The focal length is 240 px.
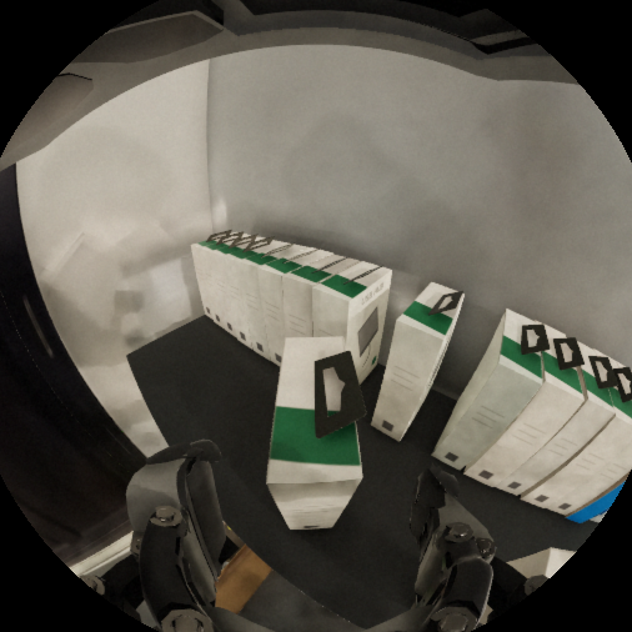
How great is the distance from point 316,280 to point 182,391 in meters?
0.253

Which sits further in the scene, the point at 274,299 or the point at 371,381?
the point at 371,381

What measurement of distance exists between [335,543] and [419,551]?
3.21 inches

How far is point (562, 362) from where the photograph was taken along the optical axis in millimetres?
126

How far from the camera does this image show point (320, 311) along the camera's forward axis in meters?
0.245

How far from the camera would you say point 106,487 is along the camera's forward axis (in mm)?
474

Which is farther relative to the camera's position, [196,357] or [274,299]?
[196,357]

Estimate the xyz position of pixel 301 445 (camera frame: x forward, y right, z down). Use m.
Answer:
(0.099, -0.006, 0.058)

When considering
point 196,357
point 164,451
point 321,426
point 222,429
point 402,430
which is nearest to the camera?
point 164,451

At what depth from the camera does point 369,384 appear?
0.332 m

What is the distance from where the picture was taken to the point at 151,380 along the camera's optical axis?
12.63 inches

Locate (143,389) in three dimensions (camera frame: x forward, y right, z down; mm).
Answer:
(303, -272, 115)

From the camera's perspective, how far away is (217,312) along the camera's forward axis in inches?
17.08

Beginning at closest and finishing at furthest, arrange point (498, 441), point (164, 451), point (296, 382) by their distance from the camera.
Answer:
point (164, 451), point (296, 382), point (498, 441)

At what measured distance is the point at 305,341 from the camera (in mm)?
164

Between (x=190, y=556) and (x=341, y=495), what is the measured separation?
0.082 m

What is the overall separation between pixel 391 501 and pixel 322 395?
0.580ft

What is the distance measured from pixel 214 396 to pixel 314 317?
18.6 centimetres

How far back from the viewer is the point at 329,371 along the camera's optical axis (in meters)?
0.140

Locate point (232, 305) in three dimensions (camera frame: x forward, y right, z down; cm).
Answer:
(37.5, -13.3, -1.7)

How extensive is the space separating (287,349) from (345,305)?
0.083m

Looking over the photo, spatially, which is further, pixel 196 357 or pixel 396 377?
pixel 196 357

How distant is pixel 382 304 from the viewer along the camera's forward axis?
291 mm
